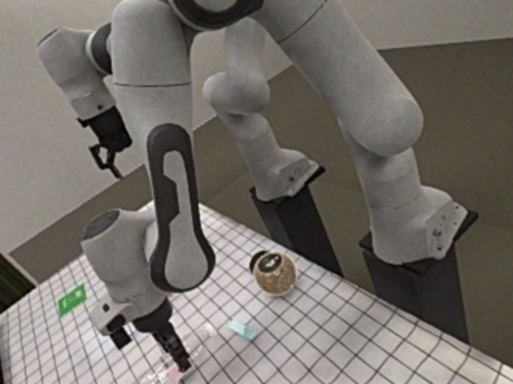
The width across the clear jar located at (282, 269) works out to ten centimetres.
Looking through the camera, the clear jar located at (282, 269) is about eighty-three centimetres away.
